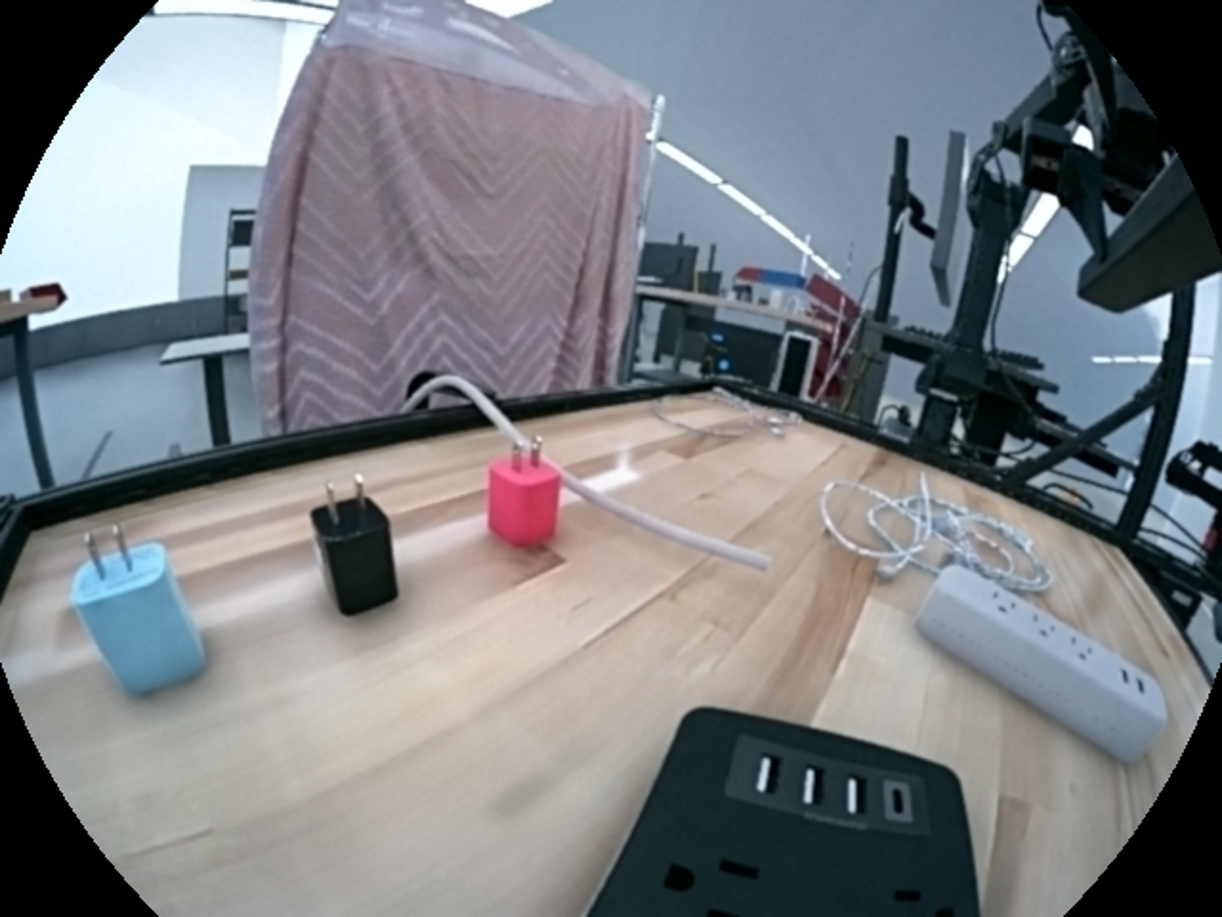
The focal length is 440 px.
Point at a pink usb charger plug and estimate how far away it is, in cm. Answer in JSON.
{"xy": [526, 486], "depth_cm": 21.2}
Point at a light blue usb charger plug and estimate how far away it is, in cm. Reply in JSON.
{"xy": [138, 629], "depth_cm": 7.8}
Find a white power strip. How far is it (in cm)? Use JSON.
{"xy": [1039, 644], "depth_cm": 12.7}
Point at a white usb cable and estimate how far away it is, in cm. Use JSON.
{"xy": [884, 574], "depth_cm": 23.2}
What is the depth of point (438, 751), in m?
0.110
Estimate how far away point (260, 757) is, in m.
0.084
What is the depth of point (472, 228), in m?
0.856
